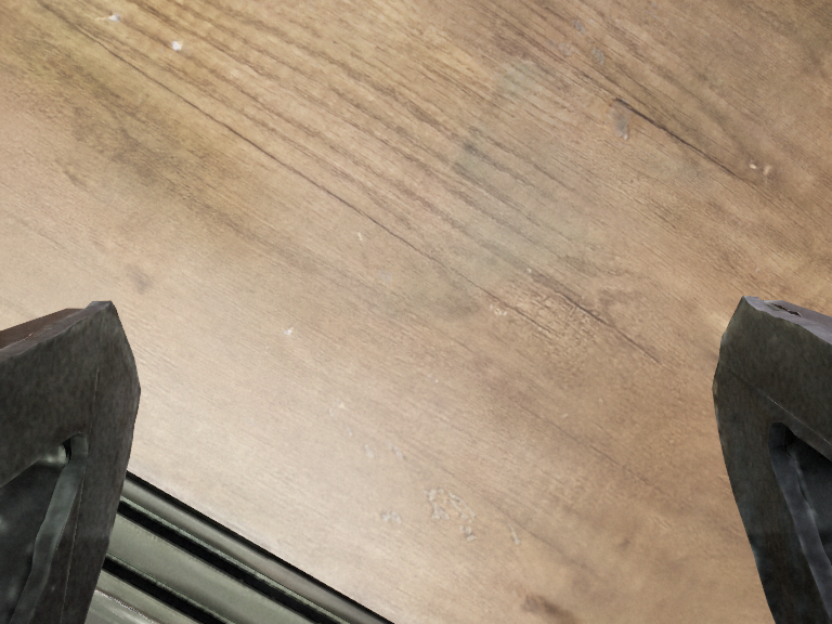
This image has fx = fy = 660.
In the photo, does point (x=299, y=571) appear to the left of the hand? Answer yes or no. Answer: yes
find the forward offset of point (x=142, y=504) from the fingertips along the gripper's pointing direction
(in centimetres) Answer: 15.7
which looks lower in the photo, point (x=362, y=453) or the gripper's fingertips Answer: point (x=362, y=453)
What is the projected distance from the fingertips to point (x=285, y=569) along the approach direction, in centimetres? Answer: 14.0
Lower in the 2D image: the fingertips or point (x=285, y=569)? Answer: point (x=285, y=569)
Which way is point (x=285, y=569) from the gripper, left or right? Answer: left
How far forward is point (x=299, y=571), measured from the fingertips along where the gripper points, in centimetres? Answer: 14.0
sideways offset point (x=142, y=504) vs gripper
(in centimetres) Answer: left: 14.4
